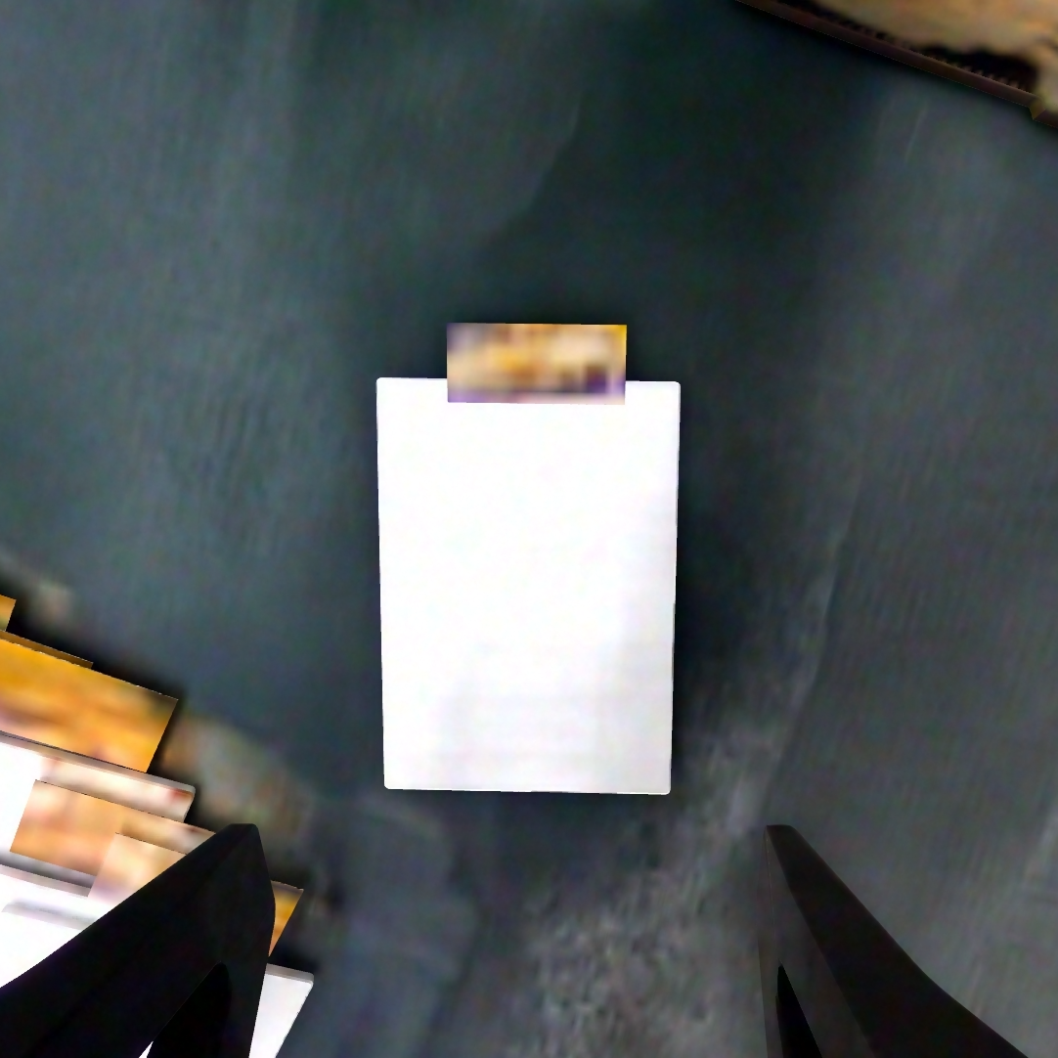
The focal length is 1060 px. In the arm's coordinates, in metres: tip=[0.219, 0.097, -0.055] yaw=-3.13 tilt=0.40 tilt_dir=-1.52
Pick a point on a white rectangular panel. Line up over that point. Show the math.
White rectangular panel: pixel (552, 671)
Going straight down, the gripper lands at: (537, 774)
Error right in the image ≈ 0.002 m
Error up in the image ≈ 0.016 m
Image right, in the arm's axes = (cos(yaw), sin(yaw)) = (cos(-3.13), sin(-3.13)) = (-1.000, -0.012)
Image up, in the arm's axes = (-sin(yaw), cos(yaw)) = (0.012, -1.000)
Move = error right * image right + error up * image up = 0.002 * (-1.000, -0.012) + 0.016 * (0.012, -1.000) = (-0.002, -0.016) m
Goal = tip + move = (0.219, 0.097) + (-0.002, -0.016) = (0.217, 0.081) m
Distance to move = sqrt((-0.002)^2 + (-0.016)^2) = 0.016 m
Lined up to begin with (within 0.02 m)? 0.016 < 0.02, so yes
